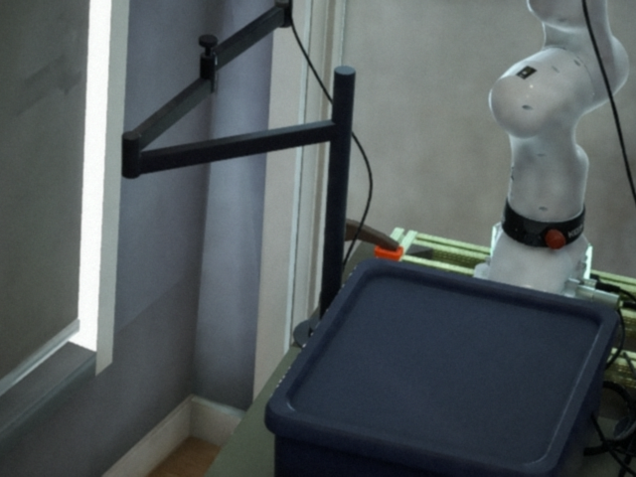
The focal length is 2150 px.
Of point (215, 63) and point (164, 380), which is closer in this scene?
point (215, 63)

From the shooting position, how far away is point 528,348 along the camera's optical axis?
2.85 metres

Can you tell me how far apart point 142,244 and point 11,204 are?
1.553ft

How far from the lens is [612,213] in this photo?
3.70 m

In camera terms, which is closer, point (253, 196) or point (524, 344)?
point (524, 344)

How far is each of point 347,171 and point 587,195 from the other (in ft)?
2.72

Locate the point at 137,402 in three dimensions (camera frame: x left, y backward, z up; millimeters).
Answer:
(329, -3923, -300)

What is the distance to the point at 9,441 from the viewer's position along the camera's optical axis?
137.23 inches

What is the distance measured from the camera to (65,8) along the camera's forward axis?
3.25 meters

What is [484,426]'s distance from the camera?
268.3 centimetres

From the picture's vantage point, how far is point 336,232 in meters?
3.04

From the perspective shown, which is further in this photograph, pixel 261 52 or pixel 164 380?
pixel 164 380

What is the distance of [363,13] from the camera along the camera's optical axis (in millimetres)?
3695

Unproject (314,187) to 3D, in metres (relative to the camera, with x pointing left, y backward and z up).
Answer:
(0.006, -3.845, 0.092)

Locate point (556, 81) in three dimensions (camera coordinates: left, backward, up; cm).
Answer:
(-32.9, -296.5, 21.6)

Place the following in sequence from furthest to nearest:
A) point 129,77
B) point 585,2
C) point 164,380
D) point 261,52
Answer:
point 164,380 > point 261,52 > point 129,77 > point 585,2

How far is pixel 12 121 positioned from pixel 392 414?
2.813 ft

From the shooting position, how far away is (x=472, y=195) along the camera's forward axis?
12.419 feet

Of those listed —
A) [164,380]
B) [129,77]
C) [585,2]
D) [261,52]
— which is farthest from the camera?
[164,380]

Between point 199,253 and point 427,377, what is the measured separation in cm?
124.5

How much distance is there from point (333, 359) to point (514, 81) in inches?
18.75

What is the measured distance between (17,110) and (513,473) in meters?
1.05

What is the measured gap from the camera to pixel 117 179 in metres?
3.53
